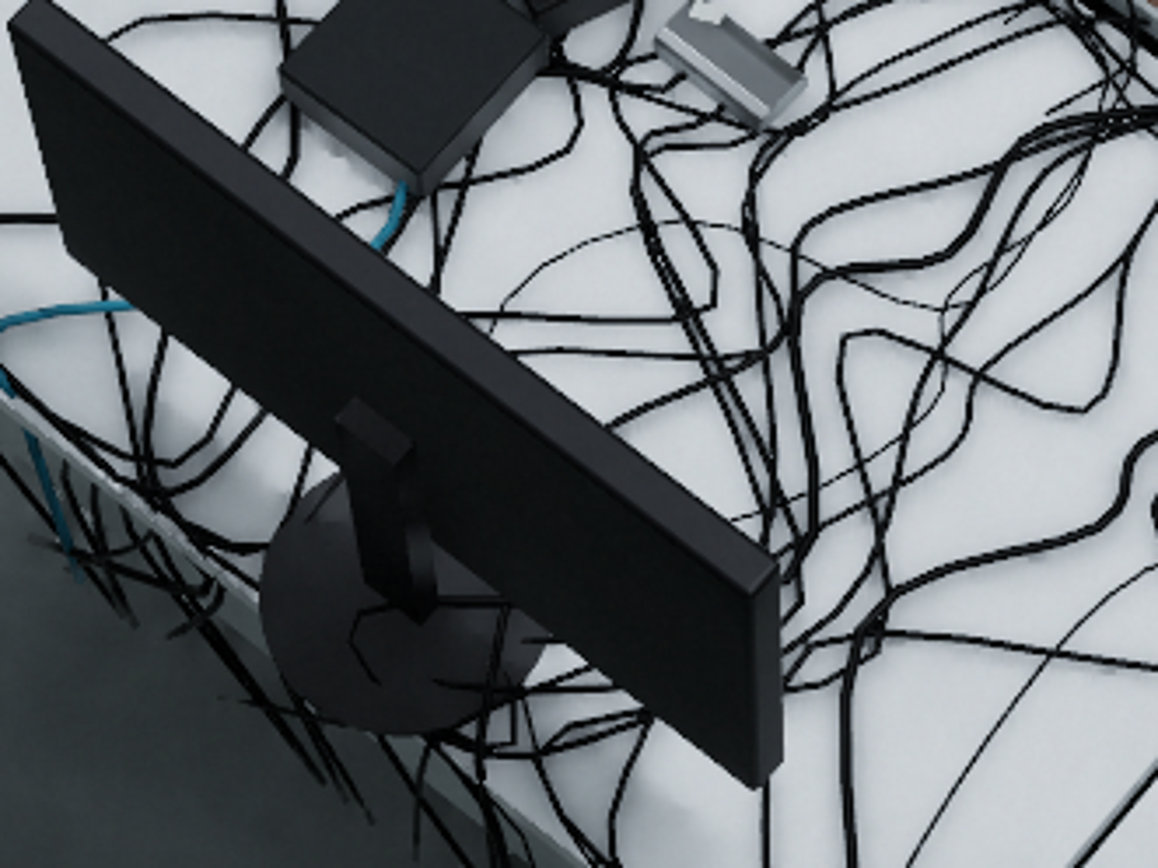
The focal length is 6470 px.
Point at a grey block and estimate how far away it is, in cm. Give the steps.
Location: (711, 57)
Edge pixels: (671, 17), (786, 111)
Apparent span = √((786 − 671)² + (111 − 17)²) = 149 px
Real span ≈ 10.4 cm
Depth = focal length × real span / apparent span = 6470 × 10.4 / 149 = 451.6 cm
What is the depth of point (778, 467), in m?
4.369
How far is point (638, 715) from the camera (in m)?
4.279
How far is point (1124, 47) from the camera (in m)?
4.502
